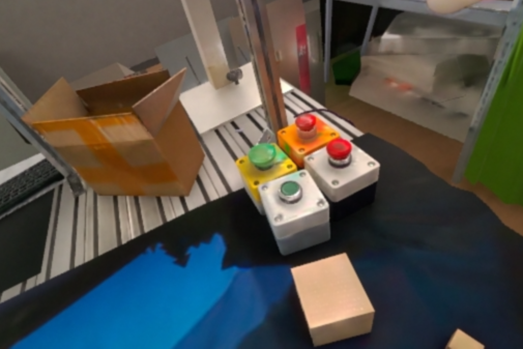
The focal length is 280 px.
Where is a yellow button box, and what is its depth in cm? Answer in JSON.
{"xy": [260, 170], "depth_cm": 39.9}
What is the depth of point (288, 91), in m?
0.647
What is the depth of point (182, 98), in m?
0.751
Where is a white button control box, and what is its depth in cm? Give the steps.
Position in the image: (293, 193)
Edge pixels: (285, 176), (310, 246)
Apparent span = √((310 - 285)² + (246 - 176)²) = 74 px
Real span ≈ 9.6 cm
Distance = focal length · real span / apparent span = 280 · 9.6 / 74 = 36.3 cm
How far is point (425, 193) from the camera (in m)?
0.377
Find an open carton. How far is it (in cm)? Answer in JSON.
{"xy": [114, 122], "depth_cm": 39.5}
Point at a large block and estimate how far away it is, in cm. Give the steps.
Position in the image: (335, 310)
Edge pixels: (322, 259), (346, 337)
Apparent span = √((346 - 322)² + (337 - 259)²) = 82 px
Real span ≈ 7.9 cm
Distance = focal length · real span / apparent span = 280 · 7.9 / 82 = 27.0 cm
